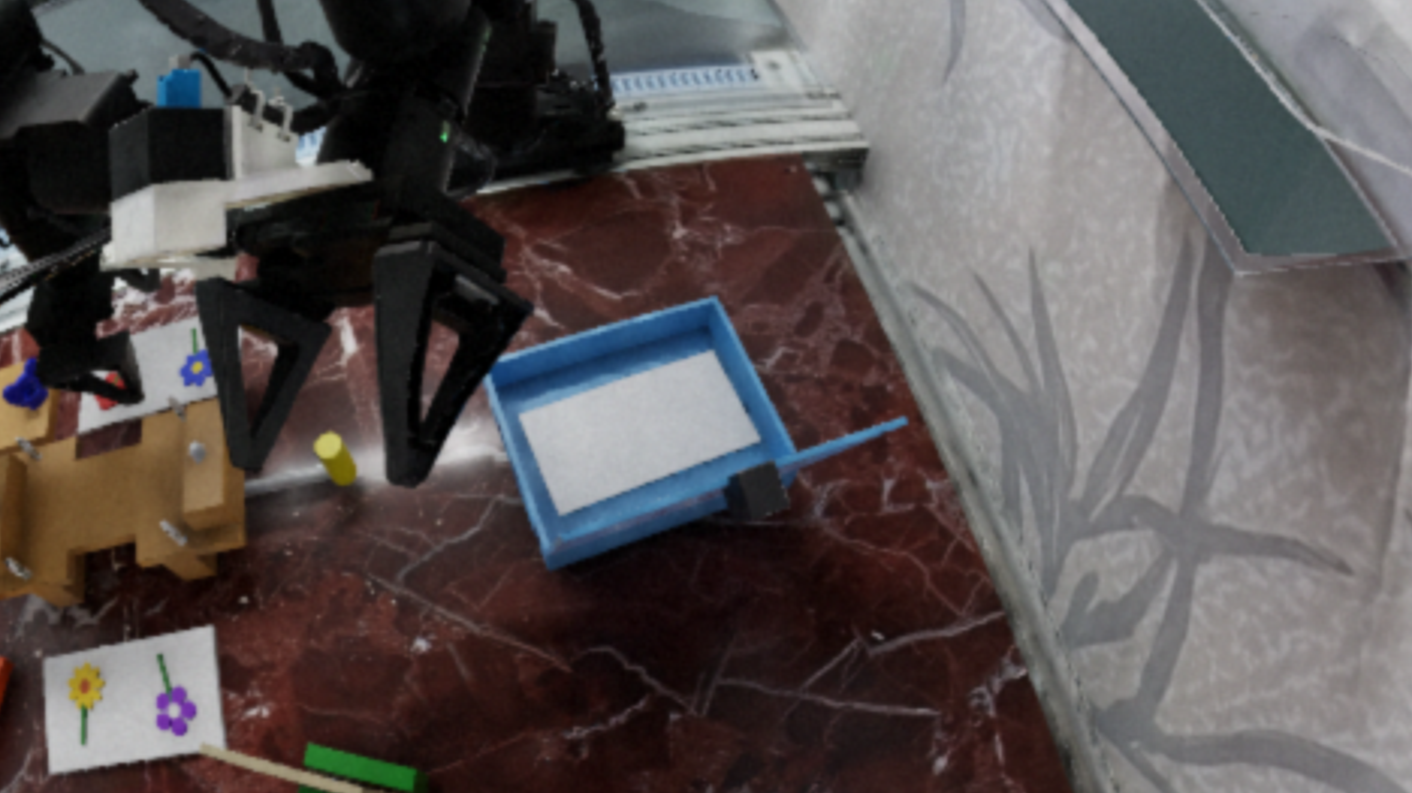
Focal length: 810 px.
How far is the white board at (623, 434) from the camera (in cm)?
53.6
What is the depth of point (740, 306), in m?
0.582
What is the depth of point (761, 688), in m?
0.476
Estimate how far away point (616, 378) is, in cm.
53.2
